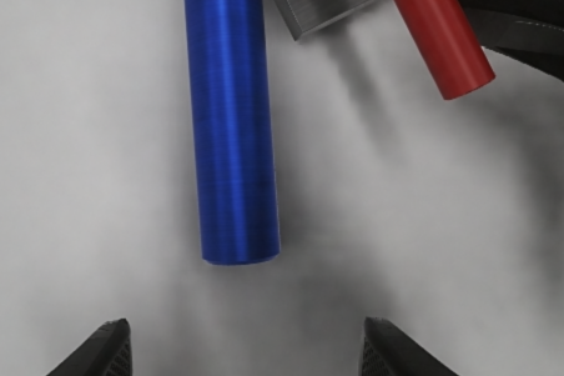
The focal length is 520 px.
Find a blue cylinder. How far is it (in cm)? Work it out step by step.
Pixel: (241, 83)
Edge pixels: (189, 87), (268, 82)
Size in the image = √((268 − 189)² + (87 − 82)²) = 79 px
Actual size ≈ 2.7 cm
Depth = focal length × actual size ÷ size in the image = 520 × 2.7 ÷ 79 = 17.8 cm
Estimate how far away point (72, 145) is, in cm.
19.3
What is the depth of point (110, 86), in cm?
19.6
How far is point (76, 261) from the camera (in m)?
0.19
